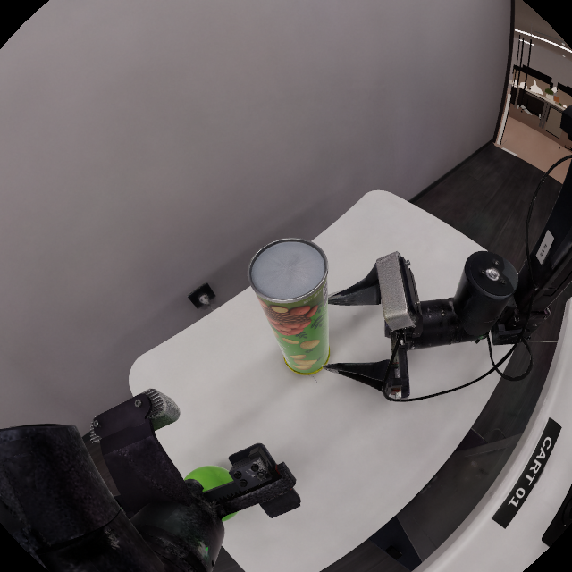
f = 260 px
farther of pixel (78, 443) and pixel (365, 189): pixel (365, 189)
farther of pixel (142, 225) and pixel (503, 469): pixel (142, 225)
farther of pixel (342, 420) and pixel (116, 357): pixel (116, 357)
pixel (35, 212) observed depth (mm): 360
